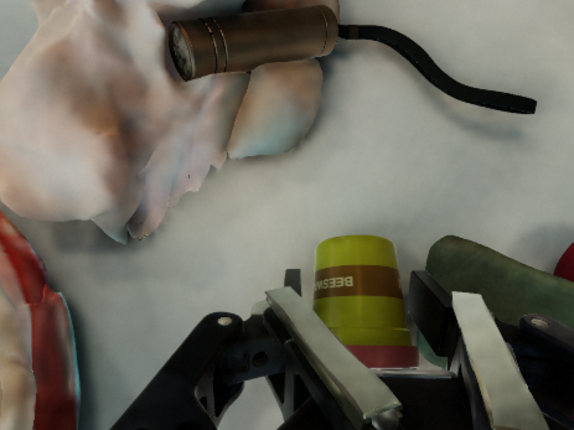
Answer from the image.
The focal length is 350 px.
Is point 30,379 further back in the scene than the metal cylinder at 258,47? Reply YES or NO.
NO
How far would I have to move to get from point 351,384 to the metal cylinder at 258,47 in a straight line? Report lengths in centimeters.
~15.5 cm
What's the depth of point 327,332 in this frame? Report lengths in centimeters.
~9.3 cm
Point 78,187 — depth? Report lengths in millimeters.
~150 mm
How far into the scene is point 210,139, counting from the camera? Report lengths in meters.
~0.191 m
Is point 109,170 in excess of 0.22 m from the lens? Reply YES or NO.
NO
